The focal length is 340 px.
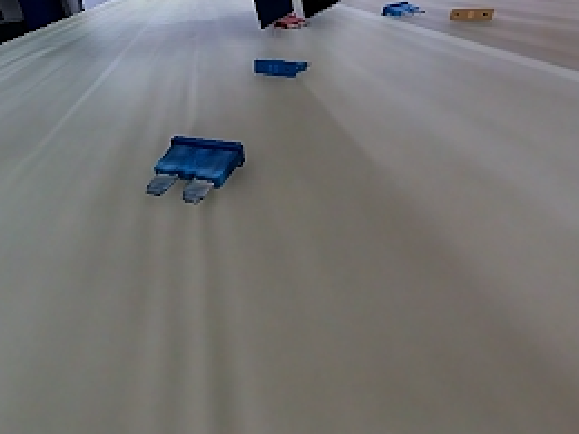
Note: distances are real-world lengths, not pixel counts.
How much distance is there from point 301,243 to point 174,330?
0.025 m

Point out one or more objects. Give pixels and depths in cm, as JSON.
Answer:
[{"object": "blue fuse", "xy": [208, 170], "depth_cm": 7.1}]

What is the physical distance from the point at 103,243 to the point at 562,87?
0.132 meters

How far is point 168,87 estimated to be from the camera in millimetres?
128

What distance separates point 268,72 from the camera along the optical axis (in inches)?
5.39

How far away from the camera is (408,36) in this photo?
183 mm

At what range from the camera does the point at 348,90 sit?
0.121 meters

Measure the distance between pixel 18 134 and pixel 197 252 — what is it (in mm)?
90

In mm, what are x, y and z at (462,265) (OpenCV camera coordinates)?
(23, 7, 57)

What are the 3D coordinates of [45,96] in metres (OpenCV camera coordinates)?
(-0.109, -0.053, 0.123)

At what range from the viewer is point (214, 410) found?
36mm

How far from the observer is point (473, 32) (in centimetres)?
18.3

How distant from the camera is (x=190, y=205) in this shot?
6.5 cm

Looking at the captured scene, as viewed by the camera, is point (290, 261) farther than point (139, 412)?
Yes

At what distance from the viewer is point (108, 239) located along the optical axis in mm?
56

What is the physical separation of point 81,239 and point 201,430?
0.135ft
